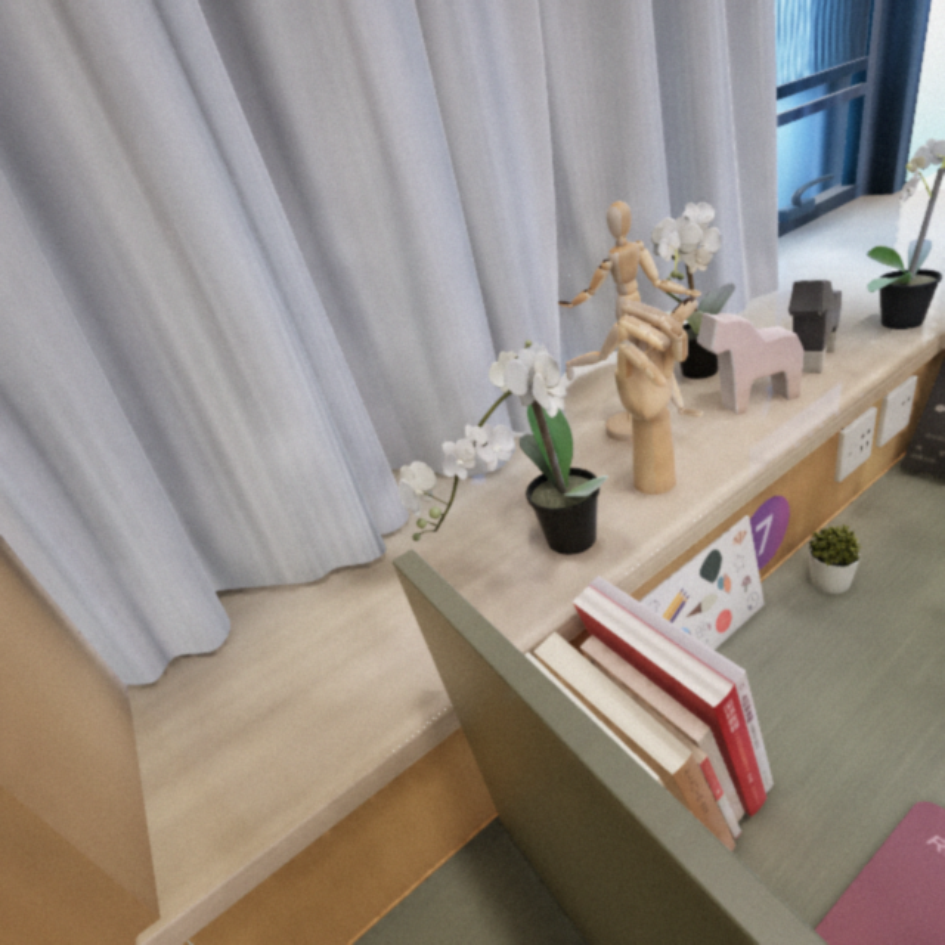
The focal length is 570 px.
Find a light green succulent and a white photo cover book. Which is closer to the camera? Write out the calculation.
Light green succulent: pixel (827, 552), depth ≈ 74.8 cm
White photo cover book: pixel (645, 612), depth ≈ 53.3 cm
Compare the depths: 53.3 < 74.8
Answer: white photo cover book
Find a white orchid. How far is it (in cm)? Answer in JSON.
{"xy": [563, 517], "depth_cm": 62.4}
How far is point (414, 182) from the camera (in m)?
0.682
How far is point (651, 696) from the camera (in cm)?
49.7
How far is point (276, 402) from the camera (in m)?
0.621
